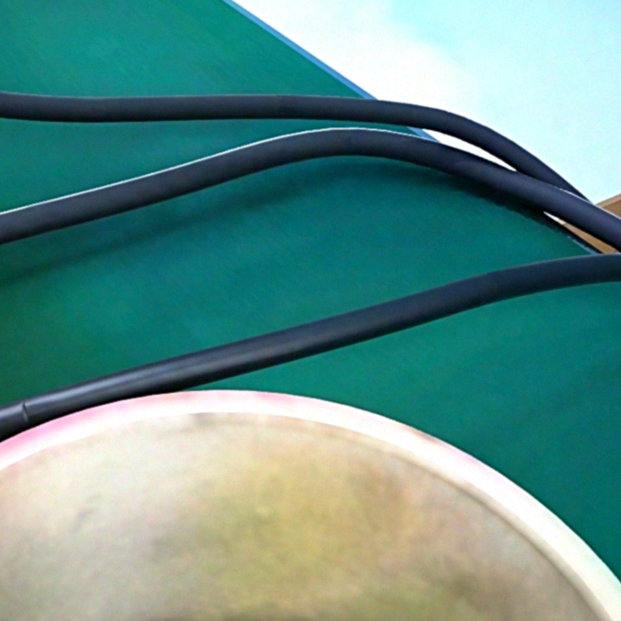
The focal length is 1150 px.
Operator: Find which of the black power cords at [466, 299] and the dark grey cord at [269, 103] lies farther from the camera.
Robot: the dark grey cord
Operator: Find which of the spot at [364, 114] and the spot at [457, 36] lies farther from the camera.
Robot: the spot at [457, 36]
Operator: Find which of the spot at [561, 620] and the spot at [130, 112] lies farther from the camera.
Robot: the spot at [130, 112]
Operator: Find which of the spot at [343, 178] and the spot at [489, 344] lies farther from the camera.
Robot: the spot at [343, 178]
